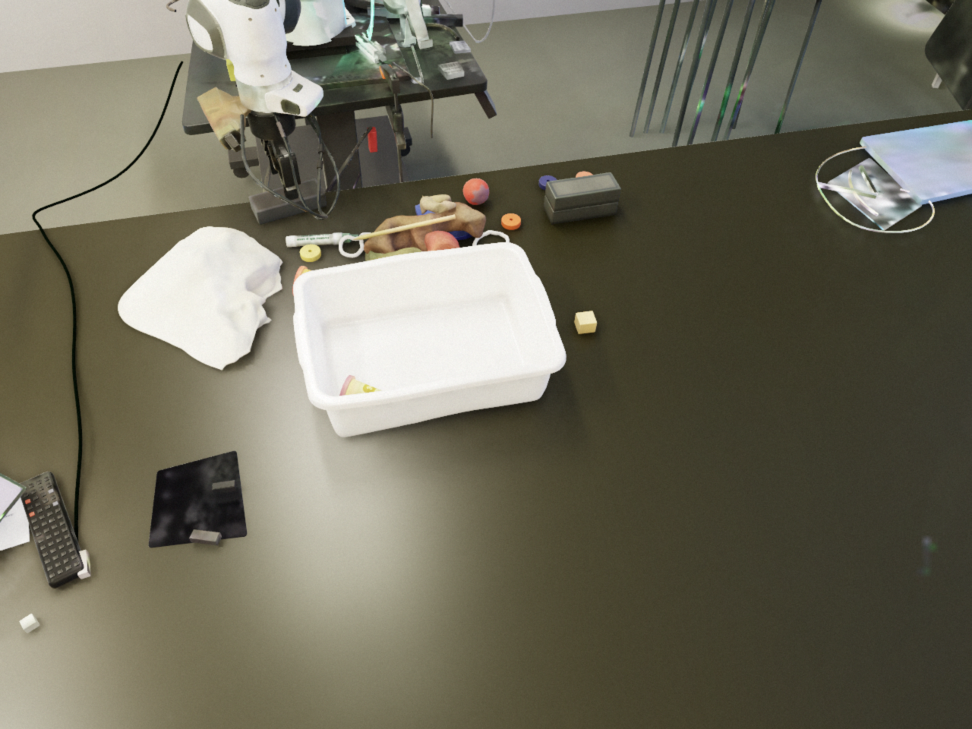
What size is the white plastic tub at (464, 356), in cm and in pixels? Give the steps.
Real span ~ 36.8 cm
Edge pixels: (298, 359), (552, 310)
Span in the image = sqrt((552 - 298)**2 + (359 - 310)**2) = 259 px
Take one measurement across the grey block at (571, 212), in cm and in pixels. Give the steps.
Real span ~ 12.5 cm
Edge pixels: (544, 210), (611, 215)
Span in the image = sqrt((611 - 544)**2 + (215 - 210)**2) = 67 px
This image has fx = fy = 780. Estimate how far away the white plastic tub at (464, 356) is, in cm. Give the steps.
Depth = focal length * real span / span in the image = 780 * 36.8 / 259 = 110.8 cm
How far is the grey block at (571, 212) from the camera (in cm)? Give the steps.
Depth = focal length * real span / span in the image = 780 * 12.5 / 67 = 145.5 cm
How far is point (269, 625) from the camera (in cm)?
94.0
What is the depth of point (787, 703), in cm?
90.1
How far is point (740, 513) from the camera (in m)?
1.06
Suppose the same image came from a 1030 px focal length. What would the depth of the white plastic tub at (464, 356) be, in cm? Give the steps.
Depth = focal length * real span / span in the image = 1030 * 36.8 / 259 = 146.3 cm
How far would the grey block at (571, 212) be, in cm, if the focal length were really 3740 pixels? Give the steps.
Depth = focal length * real span / span in the image = 3740 * 12.5 / 67 = 697.8 cm
